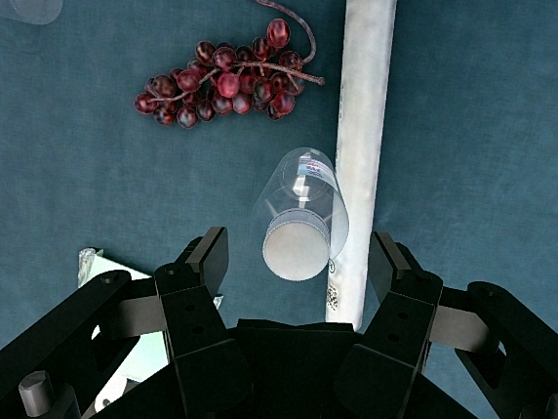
The spot at column 152, row 32 is how far from the camera? In millimetres, please.
288 millimeters.
From the spot at column 261, row 350, how far is the spot at column 385, row 155? In millimetres, please.
269 millimeters.
depth check: the spot at column 375, row 117 vs the spot at column 278, row 303, which is farther
The spot at column 278, row 303.
Measure the straight-line distance from the spot at column 375, row 117 to the spot at column 152, row 32. In millimetres, please.
210 millimeters.
